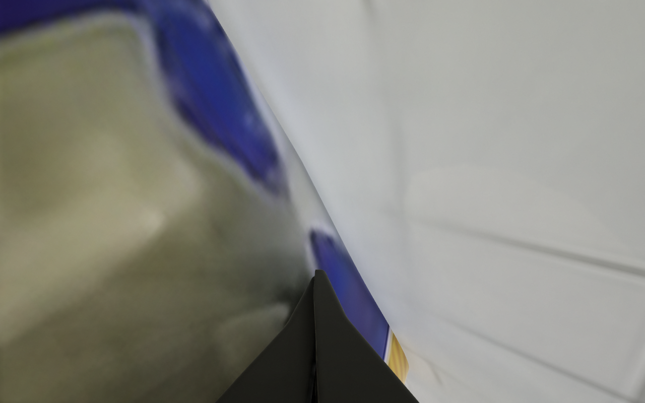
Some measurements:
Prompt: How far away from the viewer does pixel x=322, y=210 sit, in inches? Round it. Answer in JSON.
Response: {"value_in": 5}

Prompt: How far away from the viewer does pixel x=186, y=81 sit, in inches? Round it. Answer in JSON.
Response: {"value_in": 3}

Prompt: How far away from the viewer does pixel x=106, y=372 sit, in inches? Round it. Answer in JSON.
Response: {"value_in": 3}

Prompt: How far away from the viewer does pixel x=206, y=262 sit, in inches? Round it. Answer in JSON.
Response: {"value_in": 3}

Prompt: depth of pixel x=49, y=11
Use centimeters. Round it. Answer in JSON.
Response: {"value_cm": 6}

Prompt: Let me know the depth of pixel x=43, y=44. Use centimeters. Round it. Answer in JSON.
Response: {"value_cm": 6}

